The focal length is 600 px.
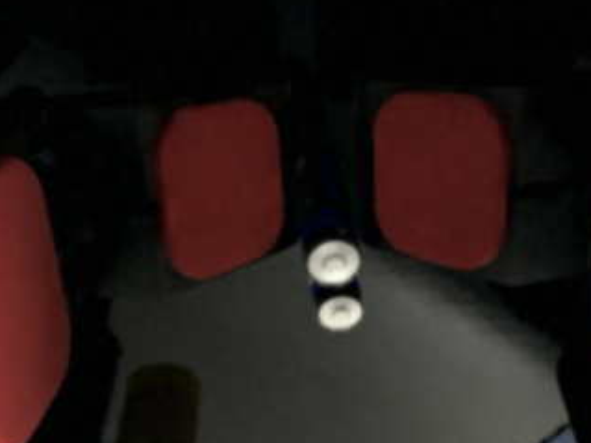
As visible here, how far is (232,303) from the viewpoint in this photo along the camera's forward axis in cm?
22.1

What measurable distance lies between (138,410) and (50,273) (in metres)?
0.18

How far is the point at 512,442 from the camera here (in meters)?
0.28

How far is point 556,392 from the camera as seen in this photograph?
264 mm

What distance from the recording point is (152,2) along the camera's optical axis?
162 millimetres

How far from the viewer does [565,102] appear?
0.344ft

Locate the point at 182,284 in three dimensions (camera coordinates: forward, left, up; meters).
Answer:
(0.121, 0.022, -0.013)

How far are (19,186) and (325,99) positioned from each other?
0.12 m

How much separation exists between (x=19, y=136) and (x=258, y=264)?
132 millimetres

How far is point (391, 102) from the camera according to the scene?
12.0 centimetres

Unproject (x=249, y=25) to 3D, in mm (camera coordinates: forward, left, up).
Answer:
(167, 13, 55)

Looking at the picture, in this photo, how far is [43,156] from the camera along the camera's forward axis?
122 mm

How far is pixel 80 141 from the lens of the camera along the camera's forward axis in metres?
0.11

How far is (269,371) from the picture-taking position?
0.24 meters

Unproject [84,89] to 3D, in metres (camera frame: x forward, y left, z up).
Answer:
(0.174, 0.060, 0.038)

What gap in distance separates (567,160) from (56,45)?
0.13 metres
